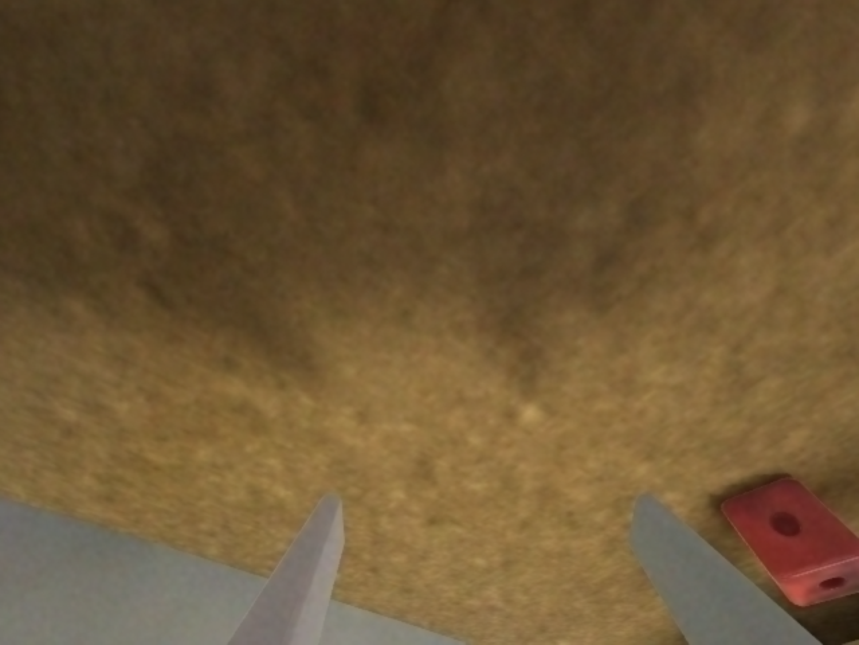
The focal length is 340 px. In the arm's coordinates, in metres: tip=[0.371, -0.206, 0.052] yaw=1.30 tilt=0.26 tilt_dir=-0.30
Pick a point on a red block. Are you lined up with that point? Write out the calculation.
Red block: at (799, 559)
Where the gripper would land: (469, 392)
Error right in the picture ≈ 0.131 m
Error up in the picture ≈ -0.059 m
Picture right, in the arm's axes = (cos(yaw), sin(yaw)) = (cos(1.30), sin(1.30)) = (0.267, 0.964)
Picture up, in the arm's axes = (-sin(yaw), cos(yaw)) = (-0.964, 0.267)
Move = error right × picture right + error up × picture up = 0.131 × (0.267, 0.964) + (-0.059) × (-0.964, 0.267) = (0.092, 0.111) m
Target = tip + move = (0.371, -0.206) + (0.092, 0.111) = (0.463, -0.095) m
Distance to move = √(0.092² + 0.111²) = 0.144 m
Lined up (within 0.02 m)? 0.144 ≥ 0.02, so no
